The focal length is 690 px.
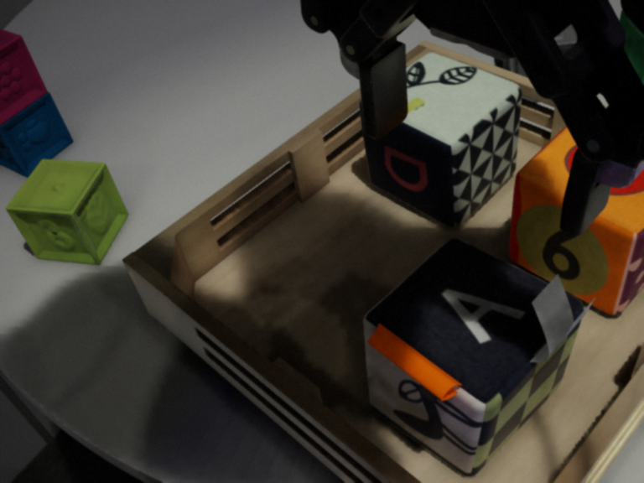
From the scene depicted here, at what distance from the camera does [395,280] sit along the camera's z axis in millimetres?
456

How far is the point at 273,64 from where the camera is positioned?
2.174 ft

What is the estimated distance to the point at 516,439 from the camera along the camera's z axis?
371mm

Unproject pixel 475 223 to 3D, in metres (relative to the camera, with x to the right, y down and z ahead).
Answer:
(0.106, -0.013, 0.482)

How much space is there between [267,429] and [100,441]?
0.327ft

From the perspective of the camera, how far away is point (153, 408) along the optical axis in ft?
1.374

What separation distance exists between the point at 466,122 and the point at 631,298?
0.145 m

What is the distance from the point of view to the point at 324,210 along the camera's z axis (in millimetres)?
510

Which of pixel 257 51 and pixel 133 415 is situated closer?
pixel 133 415

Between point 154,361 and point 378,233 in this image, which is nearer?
point 154,361

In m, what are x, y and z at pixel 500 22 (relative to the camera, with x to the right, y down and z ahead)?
(0.052, -0.064, 0.201)

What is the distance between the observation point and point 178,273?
0.436 meters

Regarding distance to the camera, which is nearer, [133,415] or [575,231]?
[575,231]

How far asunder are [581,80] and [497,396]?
156 millimetres

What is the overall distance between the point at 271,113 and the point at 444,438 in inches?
13.90

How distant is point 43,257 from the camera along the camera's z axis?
517mm

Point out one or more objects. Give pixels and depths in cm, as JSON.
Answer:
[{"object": "lime green block", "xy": [48, 221], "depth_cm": 48.5}, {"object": "patterned cube", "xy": [438, 135], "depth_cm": 43.2}]

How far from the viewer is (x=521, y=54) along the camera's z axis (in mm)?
203
